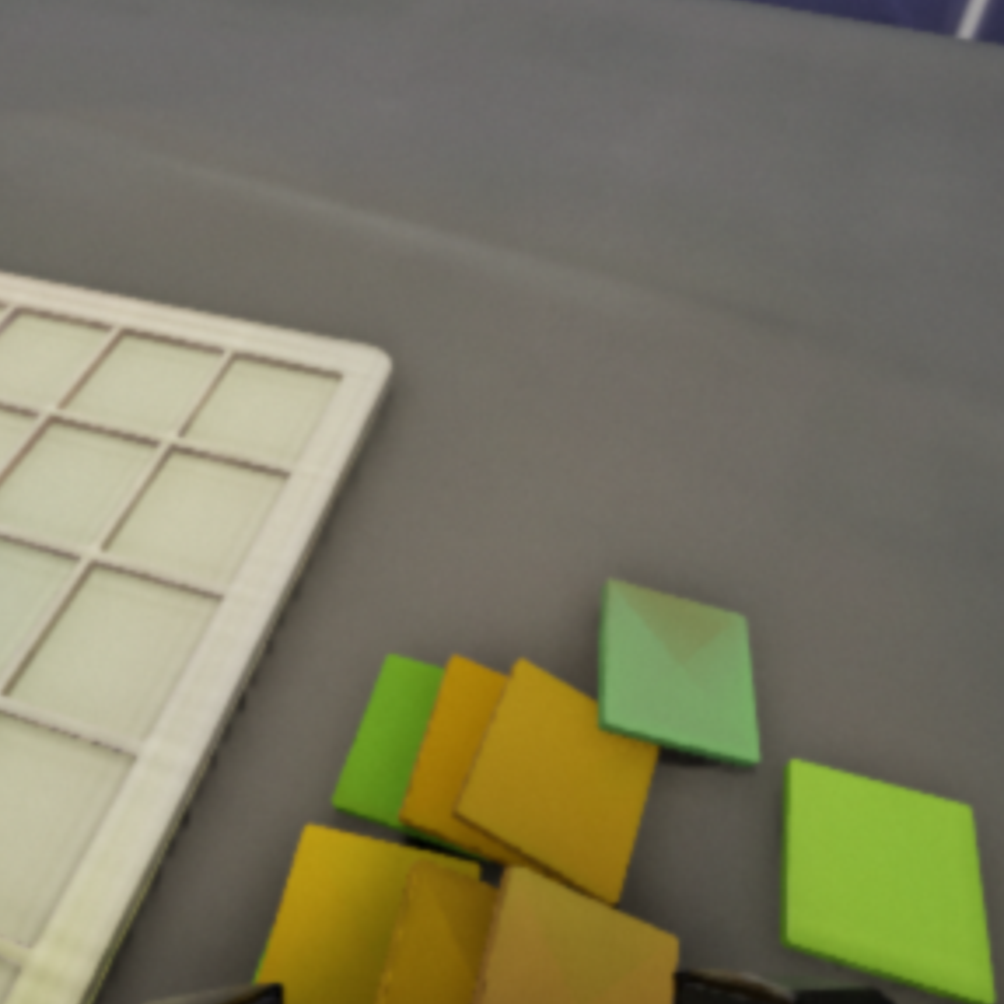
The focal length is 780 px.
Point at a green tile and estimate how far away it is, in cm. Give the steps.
Location: (690, 676)
Opposite edges: (598, 652), (751, 692)
Span in the image = sqrt((751 - 598)^2 + (692 - 652)^2) = 158 px
True span ≈ 2.7 cm
Distance = focal length * true span / span in the image = 780 * 2.7 / 158 = 13.3 cm
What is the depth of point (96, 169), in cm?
24.6
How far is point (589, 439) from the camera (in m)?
0.172
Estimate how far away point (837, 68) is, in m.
0.279
